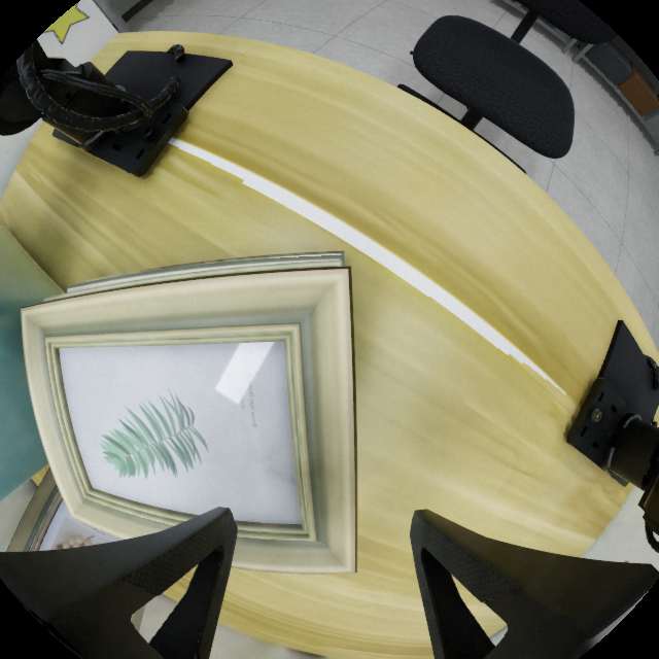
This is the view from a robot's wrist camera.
* **gripper-frame in-plane fingertip move to the spot at 600,393:** Right 247 mm; up 7 mm.
* **gap fingertips the spot at 328,293:** 83 mm.
* **gripper tip distance to the spot at 469,427:** 148 mm.
* **the spot at 600,393 offset from the fingertips along pointing direction:** 87 mm.
